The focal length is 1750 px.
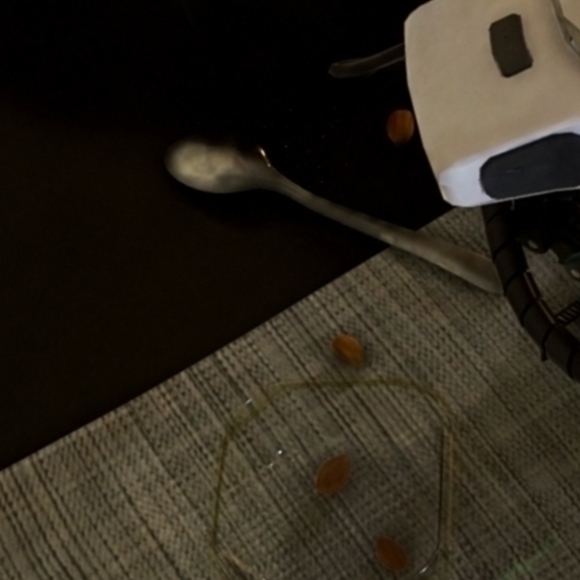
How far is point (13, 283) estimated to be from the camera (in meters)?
0.746

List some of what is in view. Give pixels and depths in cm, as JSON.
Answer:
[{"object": "clear container", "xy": [308, 562], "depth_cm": 63.9}, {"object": "silver spoon", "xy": [190, 163], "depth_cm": 74.3}, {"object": "almond", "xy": [336, 468], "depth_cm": 65.0}]

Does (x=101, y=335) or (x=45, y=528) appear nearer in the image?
(x=45, y=528)

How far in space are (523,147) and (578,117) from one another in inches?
0.69

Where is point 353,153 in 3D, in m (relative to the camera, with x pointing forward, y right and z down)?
(0.746, 0.027, -0.058)

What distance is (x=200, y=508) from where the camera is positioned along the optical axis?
66.3cm

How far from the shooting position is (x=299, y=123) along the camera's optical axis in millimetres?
762

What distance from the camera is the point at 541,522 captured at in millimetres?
630

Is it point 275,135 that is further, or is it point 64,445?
point 275,135

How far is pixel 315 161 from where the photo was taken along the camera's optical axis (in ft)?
2.455

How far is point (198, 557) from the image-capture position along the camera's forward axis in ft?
2.137

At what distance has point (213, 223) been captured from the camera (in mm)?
741

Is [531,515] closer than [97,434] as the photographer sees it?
Yes

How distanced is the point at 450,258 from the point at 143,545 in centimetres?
16.5

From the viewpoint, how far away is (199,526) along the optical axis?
659mm

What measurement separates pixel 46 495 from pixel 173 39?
0.237 metres

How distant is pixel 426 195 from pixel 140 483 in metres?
0.169

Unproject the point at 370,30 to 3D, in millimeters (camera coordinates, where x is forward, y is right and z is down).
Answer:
(716, 32, -105)
